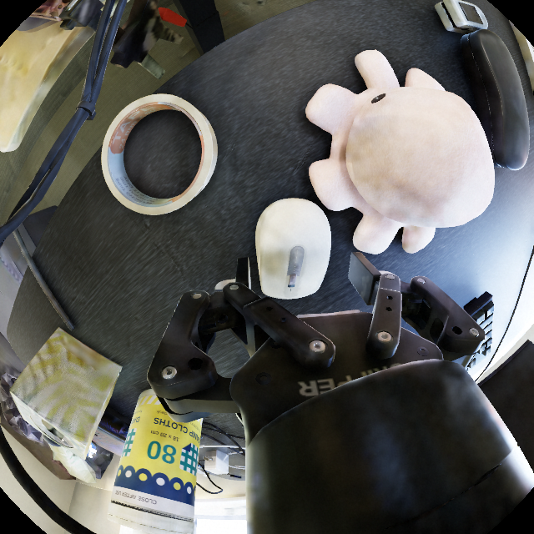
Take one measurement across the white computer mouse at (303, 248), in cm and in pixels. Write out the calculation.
Real size ~ 5.9 cm
Opposite edges: (256, 248), (330, 248)
Apparent size = 330 - 256 = 74 px
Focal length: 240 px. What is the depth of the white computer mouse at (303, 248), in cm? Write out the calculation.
Distance from the camera = focal length * real size / apparent size = 240 * 5.9 / 74 = 19.1 cm
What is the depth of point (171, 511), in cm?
14.4
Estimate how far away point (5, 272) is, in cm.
48.5
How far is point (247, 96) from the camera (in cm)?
15.4
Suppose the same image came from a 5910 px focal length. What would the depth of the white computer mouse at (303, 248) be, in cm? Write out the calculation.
Distance from the camera = focal length * real size / apparent size = 5910 * 5.9 / 74 = 471.2 cm
